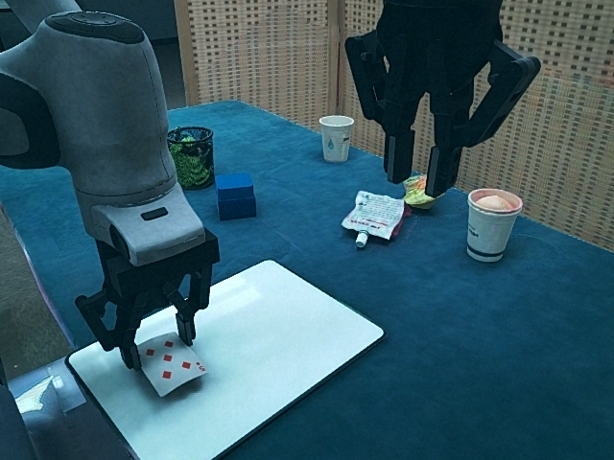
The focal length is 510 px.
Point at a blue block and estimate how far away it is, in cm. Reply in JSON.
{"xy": [239, 197], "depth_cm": 84.9}
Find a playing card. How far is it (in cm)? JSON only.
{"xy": [159, 366], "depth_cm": 53.4}
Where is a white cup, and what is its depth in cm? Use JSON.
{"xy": [342, 127], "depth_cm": 104.3}
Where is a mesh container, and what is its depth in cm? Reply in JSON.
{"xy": [202, 140], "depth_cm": 92.6}
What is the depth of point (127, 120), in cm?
38.9
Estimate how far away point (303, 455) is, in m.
0.47
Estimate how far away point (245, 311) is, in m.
0.64
